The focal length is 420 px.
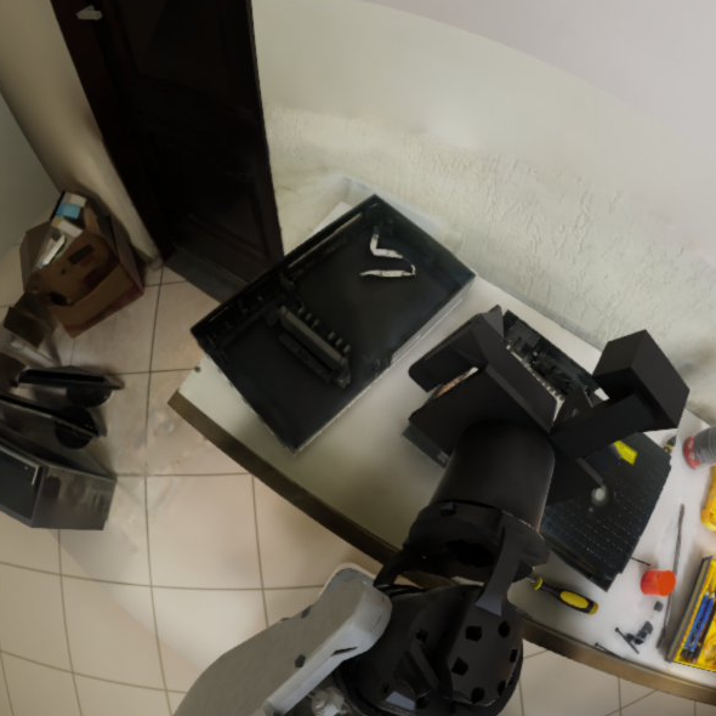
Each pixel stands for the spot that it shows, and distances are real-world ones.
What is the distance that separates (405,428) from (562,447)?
0.849ft

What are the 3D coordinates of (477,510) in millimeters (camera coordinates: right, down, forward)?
(50, 65, 167)

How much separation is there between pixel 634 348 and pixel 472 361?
89 millimetres

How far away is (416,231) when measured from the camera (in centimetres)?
53.5

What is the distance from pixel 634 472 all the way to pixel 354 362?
34.7 centimetres

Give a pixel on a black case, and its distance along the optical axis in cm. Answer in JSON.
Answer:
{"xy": [242, 334], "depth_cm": 51.0}

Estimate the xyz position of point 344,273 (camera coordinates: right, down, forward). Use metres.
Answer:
(-0.019, -0.111, 0.548)

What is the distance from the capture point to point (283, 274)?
52.6 centimetres

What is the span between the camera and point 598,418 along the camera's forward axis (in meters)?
0.16

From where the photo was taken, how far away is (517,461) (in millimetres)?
188

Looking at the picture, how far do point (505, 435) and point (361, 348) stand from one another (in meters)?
0.32

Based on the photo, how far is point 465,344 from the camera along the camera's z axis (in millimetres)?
216

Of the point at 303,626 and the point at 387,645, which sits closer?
the point at 387,645

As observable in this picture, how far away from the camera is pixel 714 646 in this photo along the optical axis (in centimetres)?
33.8

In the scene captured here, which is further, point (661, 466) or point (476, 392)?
point (661, 466)

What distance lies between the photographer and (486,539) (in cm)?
16.7

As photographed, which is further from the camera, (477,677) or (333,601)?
(333,601)

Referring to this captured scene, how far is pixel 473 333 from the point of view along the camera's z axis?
0.689ft
